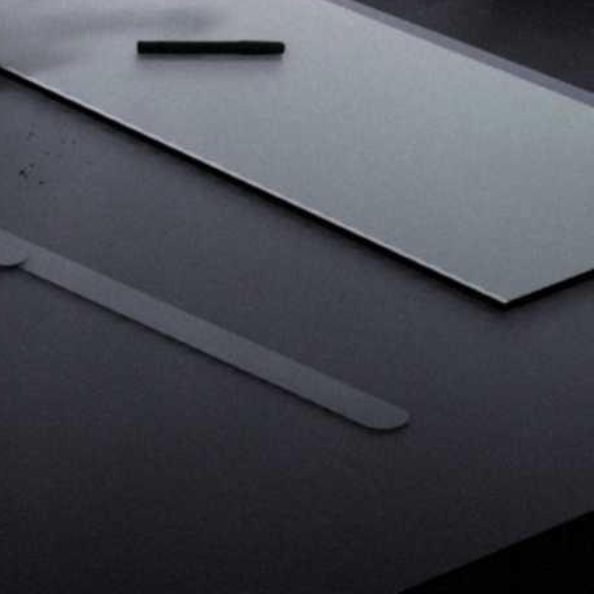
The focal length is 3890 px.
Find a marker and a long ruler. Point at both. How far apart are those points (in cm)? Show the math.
Marker: at (152, 49), depth ≈ 344.8 cm
Long ruler: at (102, 296), depth ≈ 300.3 cm
Difference in the image plane ≈ 21.5 cm
Depth difference = 344.8 - 300.3 = 44.5 cm
Straight-line distance = √(difference in the image plane² + depth difference²) = √(21.5² + 44.5²) = 49.4 cm
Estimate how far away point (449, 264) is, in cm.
299.5
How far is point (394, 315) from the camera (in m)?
2.938
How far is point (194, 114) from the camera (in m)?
3.316
